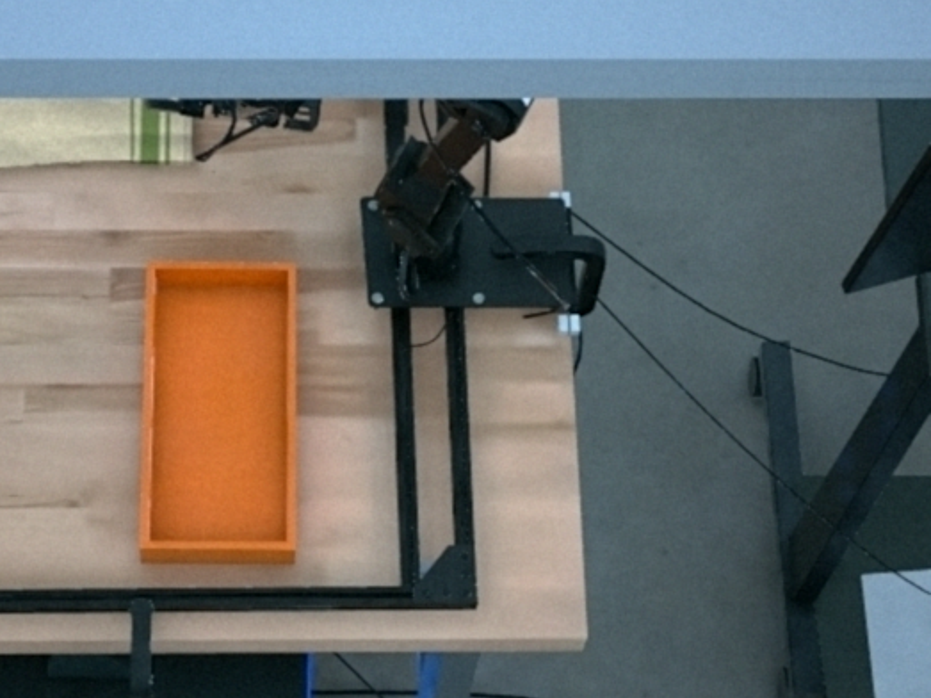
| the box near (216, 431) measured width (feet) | 0.5 |
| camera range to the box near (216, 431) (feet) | 9.0 |
